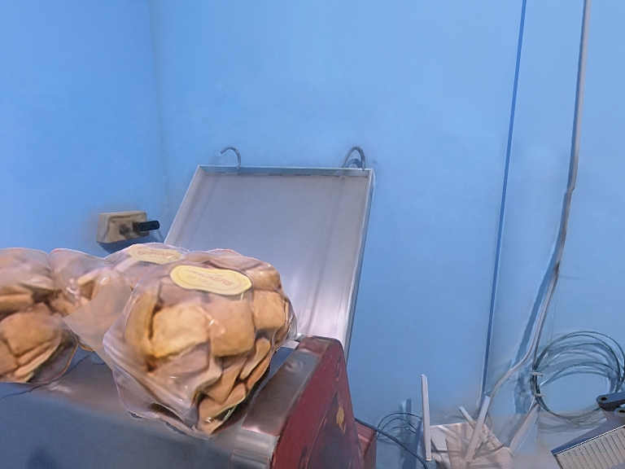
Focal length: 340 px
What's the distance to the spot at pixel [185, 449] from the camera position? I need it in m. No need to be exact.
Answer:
about 0.25 m
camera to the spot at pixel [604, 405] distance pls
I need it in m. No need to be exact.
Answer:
about 0.28 m
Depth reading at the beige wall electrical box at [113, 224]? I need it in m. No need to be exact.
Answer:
about 0.88 m
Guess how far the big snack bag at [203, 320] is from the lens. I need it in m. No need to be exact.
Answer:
about 0.22 m
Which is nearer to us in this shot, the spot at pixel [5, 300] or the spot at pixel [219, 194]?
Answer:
the spot at pixel [5, 300]
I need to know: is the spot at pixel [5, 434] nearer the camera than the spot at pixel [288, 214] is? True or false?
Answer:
true
